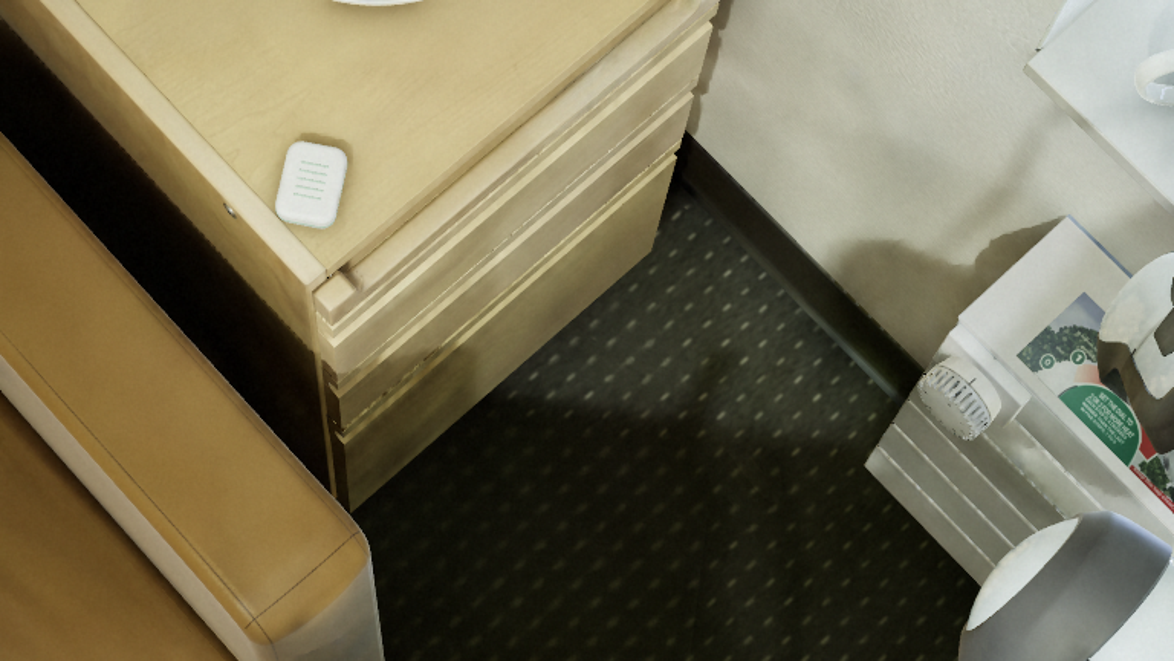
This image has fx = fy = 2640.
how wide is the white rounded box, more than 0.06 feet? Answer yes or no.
yes
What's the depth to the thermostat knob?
6.5 feet
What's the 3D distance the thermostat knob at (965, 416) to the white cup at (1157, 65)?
1.1 feet
